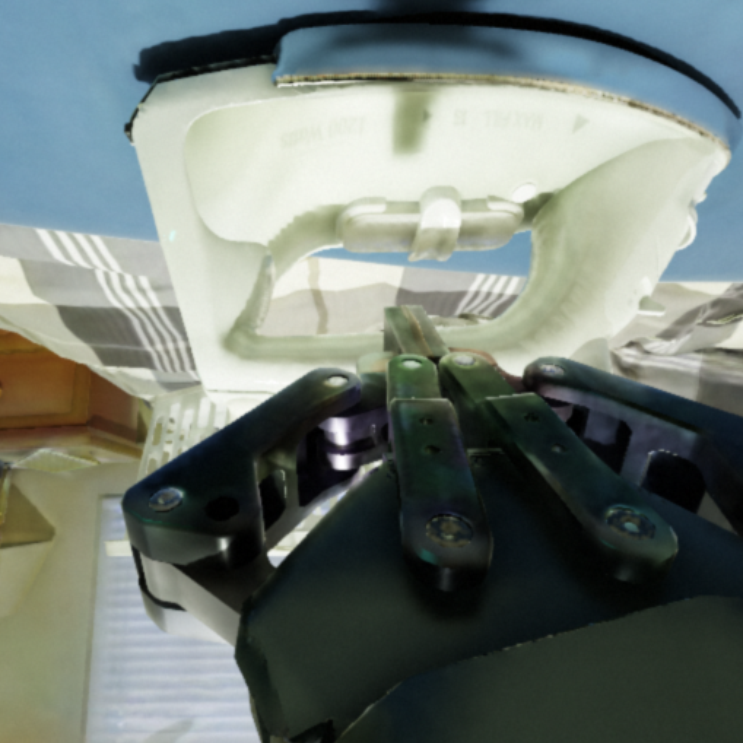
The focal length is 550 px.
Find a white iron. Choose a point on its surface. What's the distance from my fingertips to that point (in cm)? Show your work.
Where the fingertips would meet: at (402, 336), depth ≈ 17.2 cm
White iron: at (609, 121), depth ≈ 19.7 cm
Forward = object depth − fingertip depth = 19.7 − 17.2 = 2.5 cm
Right of the fingertips ≈ 7.9 cm
Down from the fingertips ≈ -7.9 cm
Distance = √(forward² + right² + down²) = √(2.5² + 7.9² + (-7.9)²) = 11.4 cm
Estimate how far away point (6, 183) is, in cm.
27.3
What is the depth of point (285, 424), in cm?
10.7
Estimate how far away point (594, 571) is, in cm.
7.5
